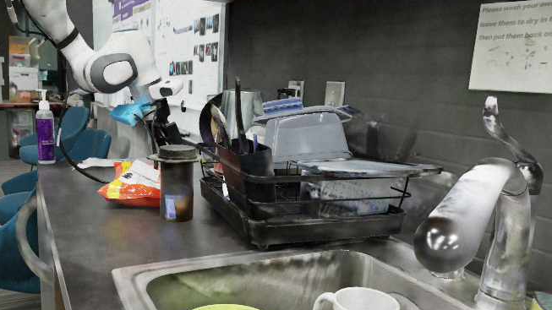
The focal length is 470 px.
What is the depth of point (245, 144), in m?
0.700
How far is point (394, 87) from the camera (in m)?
0.894
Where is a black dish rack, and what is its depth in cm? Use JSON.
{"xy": [387, 223], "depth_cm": 78.4}
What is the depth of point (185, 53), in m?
2.350
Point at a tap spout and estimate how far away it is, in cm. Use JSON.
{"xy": [500, 183], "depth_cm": 38.5}
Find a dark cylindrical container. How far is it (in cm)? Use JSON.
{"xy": [177, 179], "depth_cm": 85.2}
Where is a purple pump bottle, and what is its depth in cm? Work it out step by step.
Pixel: (41, 131)
Edge pixels: (43, 89), (47, 163)
Apparent span = √((47 − 43)² + (163 − 89)²) = 74 px
Actual span ≈ 21.2 cm
Distance from the camera = focal length × actual span ÷ apparent span = 470 × 21.2 ÷ 74 = 134.6 cm
